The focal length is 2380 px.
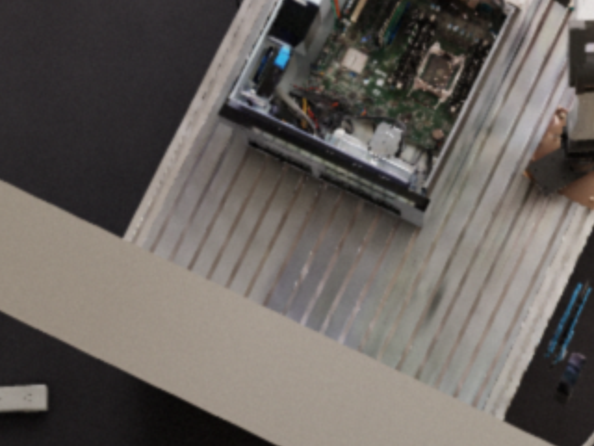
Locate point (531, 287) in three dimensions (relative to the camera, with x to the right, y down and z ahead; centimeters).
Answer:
(44.8, 12.3, 454.4)

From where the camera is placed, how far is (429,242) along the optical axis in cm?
456.0

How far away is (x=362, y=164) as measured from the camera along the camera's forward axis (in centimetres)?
441.5

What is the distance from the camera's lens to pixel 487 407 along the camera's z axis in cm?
449.9

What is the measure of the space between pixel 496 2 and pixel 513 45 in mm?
165

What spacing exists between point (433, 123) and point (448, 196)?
0.466 feet

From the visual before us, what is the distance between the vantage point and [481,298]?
14.883ft

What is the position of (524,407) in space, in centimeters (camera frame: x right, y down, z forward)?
(50.8, 41.3, 532.0)

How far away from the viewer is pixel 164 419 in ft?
17.579

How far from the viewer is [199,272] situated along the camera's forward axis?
456.9 centimetres

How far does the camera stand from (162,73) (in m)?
5.485

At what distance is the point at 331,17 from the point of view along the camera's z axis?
4.630m

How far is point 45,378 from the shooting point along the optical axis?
5.387m

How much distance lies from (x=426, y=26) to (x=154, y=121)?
104.2cm

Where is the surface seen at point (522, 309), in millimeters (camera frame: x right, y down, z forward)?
(429, 164, 4530)
